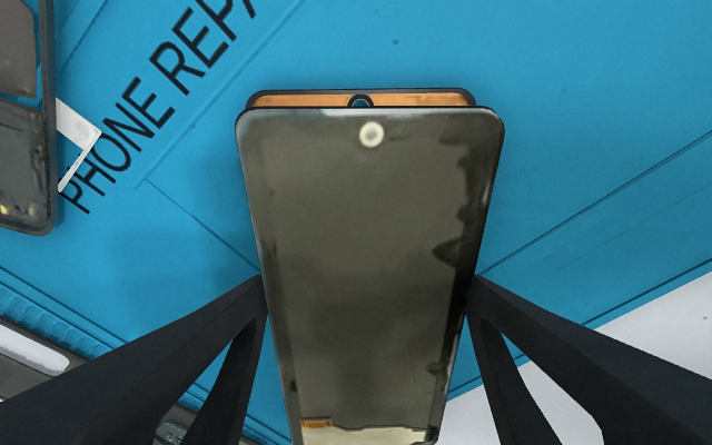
The distance from the fingertips to the white l-shaped bracket at (85, 139) is 0.106 meters.
